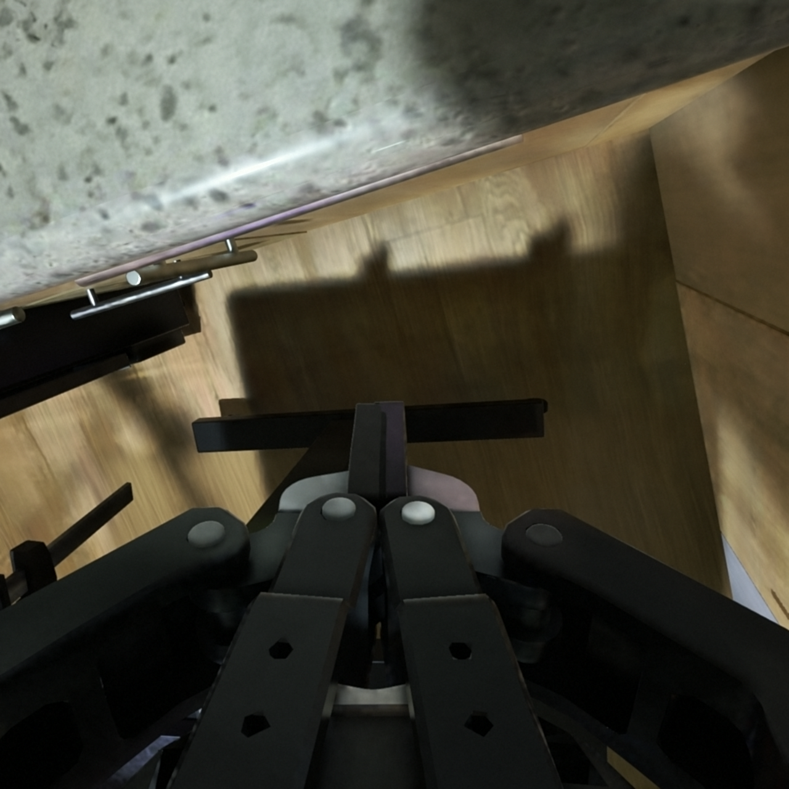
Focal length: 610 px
Question: Tell me the end-effector-frame translation to the point at (399, 172). (in centimetres) Just the number. Use signs: + is right and up and forward.
Answer: (+0.4, +5.1, +6.9)

Question: Align with the point at (156, 169): left or right?
Answer: left

Question: sideways move needed to align with the point at (90, 186) in centimetres? Just the number. Count right as positive.
Answer: -9.0

Question: on the wrist cam picture how far up or down is the point at (90, 186) from where the fingers aim
(in centimetres) Just the number. Positive means up.
Answer: +4.7

Question: How far ahead, along the approach direction, is the point at (90, 186) from the gripper fingers in centimetres? Just the number.
Answer: 7.4

Question: Determine if the end effector, advanced 20 cm along its pointing direction, would still be short of the point at (156, 169). Write 1 for yes and 0 for no.
Answer: 0

